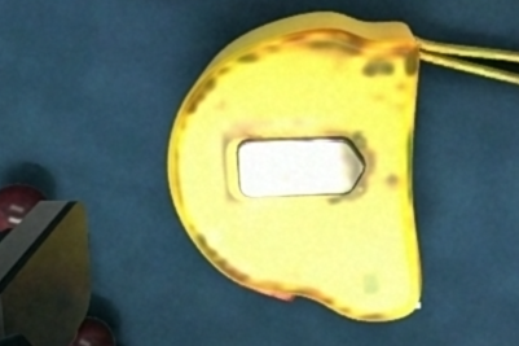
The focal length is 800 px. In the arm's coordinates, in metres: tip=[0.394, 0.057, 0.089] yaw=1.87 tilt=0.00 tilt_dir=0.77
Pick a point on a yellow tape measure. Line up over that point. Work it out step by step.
Yellow tape measure: pixel (326, 197)
Spot straight below the gripper: (324, 159)
Error right in the image ≈ 0.001 m
Error up in the image ≈ -0.012 m
Image right, in the arm's axes = (cos(yaw), sin(yaw)) = (cos(1.87), sin(1.87)) = (-0.295, 0.956)
Image up, in the arm's axes = (-sin(yaw), cos(yaw)) = (-0.956, -0.295)
Move = error right · image right + error up · image up = 0.001 · (-0.295, 0.956) + (-0.012) · (-0.956, -0.295) = (0.011, 0.004) m
Target = tip + move = (0.394, 0.057) + (0.011, 0.004) = (0.405, 0.061) m
Distance to move = √(0.011² + 0.004²) = 0.012 m
Lined up before the move (within 0.02 m)? 0.012 < 0.02, so yes
